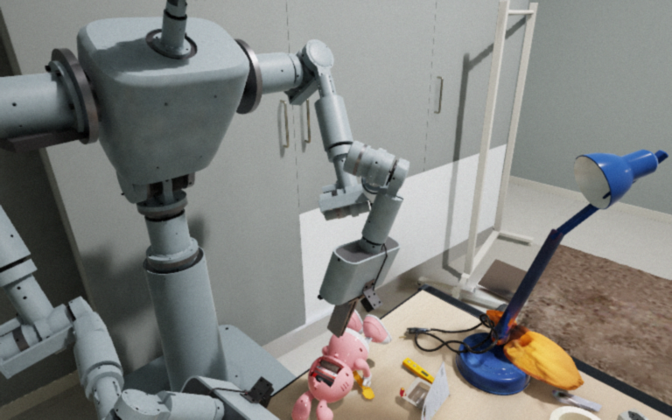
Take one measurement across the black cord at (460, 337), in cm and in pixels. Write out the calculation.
Actual span ~ 18.0 cm
Edges: (416, 345), (496, 331)
Span in pixels = sqrt((496 - 416)**2 + (345 - 331)**2) = 81 px
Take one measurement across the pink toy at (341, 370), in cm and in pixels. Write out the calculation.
Actual span ~ 12.7 cm
Edges: (315, 359), (370, 383)
Span in pixels = sqrt((370 - 315)**2 + (383 - 359)**2) = 60 px
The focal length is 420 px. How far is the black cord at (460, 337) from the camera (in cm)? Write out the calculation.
Distance from the camera = focal length * actual span / span in pixels = 420 * 18.0 / 81 = 93.3 cm
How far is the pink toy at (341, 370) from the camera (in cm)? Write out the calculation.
Distance from the camera = focal length * actual span / span in pixels = 420 * 12.7 / 60 = 88.9 cm
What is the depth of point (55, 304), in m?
1.69
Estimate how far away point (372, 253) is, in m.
0.67
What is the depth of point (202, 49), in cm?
81.0
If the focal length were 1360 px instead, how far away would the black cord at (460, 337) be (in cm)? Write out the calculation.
Distance from the camera = focal length * actual span / span in pixels = 1360 * 18.0 / 81 = 302.2 cm
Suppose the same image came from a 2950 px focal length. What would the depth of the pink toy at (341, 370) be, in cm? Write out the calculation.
Distance from the camera = focal length * actual span / span in pixels = 2950 * 12.7 / 60 = 624.4 cm
